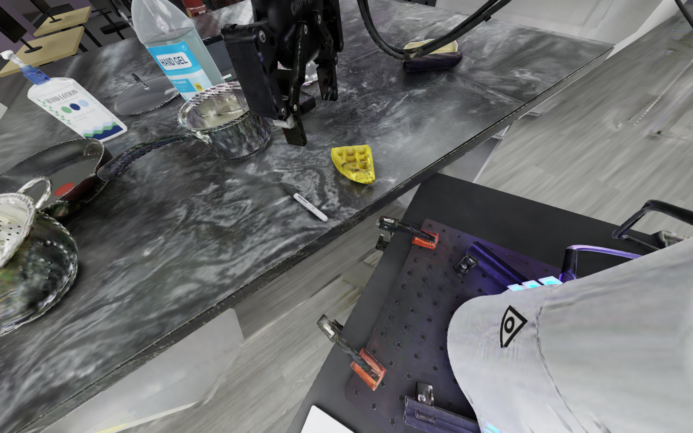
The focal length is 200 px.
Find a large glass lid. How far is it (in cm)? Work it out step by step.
Pixel: (137, 97)
Edge pixels: (120, 93), (177, 98)
Apparent size = √((177 - 120)² + (98 - 93)²) = 57 px
Real size ≈ 19.9 cm
Depth = focal length × real size / apparent size = 200 × 19.9 / 57 = 69.8 cm
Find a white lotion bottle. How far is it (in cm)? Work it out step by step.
Pixel: (72, 99)
Edge pixels: (67, 125), (89, 93)
Apparent size = √((89 - 67)² + (125 - 93)²) = 39 px
Real size ≈ 10.5 cm
Depth = focal length × real size / apparent size = 200 × 10.5 / 39 = 53.8 cm
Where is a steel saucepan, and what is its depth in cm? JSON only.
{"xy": [208, 125], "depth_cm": 49.7}
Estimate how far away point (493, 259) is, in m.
0.313
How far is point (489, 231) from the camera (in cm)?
37.2
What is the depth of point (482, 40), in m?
0.655
